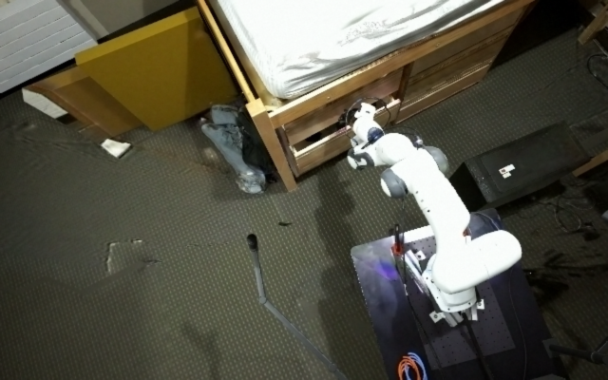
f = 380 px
> The black box located at 509,167 and the point at 536,200: which one is nearer to the camera?
The black box located at 509,167
> From the camera, how far is the flat yellow panel located at 145,73?
Roughly 2.09 meters
> Judging by depth only, is the point at 127,164 nearer to the viewer than the point at 407,328? Reply YES or NO.
NO
> More than 0.67 meters between the camera and the point at 434,371? Reply YES or NO.
YES
> how far between the black box located at 509,167 and the flat yellow panel located at 145,73
Roughly 1.94 meters
> Out of the point at 124,63 and the point at 510,112, which is closer in?
The point at 124,63
